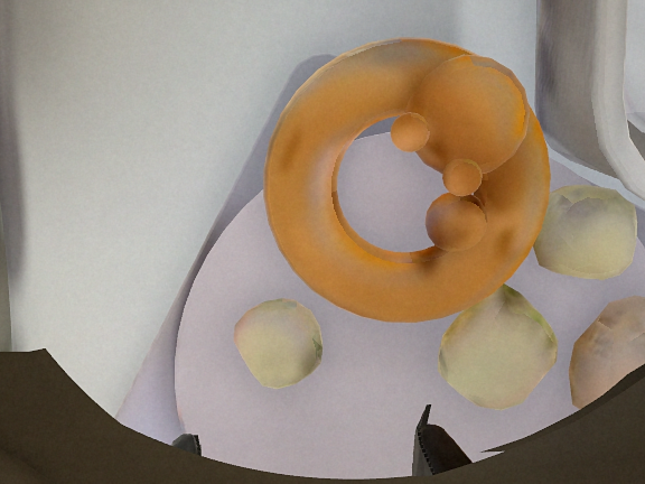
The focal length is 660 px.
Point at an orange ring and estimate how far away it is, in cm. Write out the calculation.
Location: (482, 241)
Edges: (263, 179), (550, 179)
Size in the image = 550 - 263 = 287 px
Real size ≈ 6.1 cm
Distance = focal length · real size / size in the image = 660 · 6.1 / 287 = 14.0 cm
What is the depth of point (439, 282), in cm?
14.4
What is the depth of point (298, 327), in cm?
15.2
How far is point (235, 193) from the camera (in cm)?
16.9
